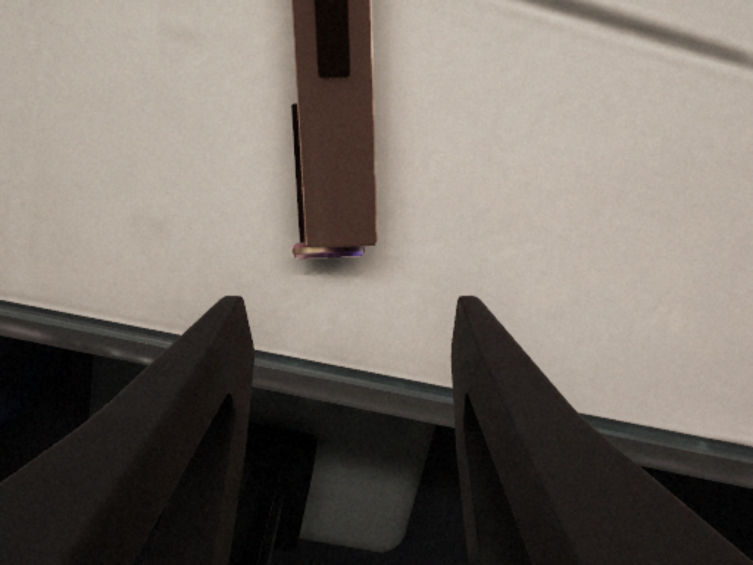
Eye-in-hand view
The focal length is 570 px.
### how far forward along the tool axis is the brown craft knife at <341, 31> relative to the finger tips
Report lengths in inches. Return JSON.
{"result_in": 1.6}

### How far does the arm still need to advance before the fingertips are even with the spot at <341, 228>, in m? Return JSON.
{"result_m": 0.025}

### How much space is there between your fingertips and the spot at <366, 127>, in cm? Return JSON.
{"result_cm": 3.8}

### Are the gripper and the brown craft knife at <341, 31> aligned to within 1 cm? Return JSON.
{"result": false}

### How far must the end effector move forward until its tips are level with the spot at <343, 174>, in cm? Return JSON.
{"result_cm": 3.0}

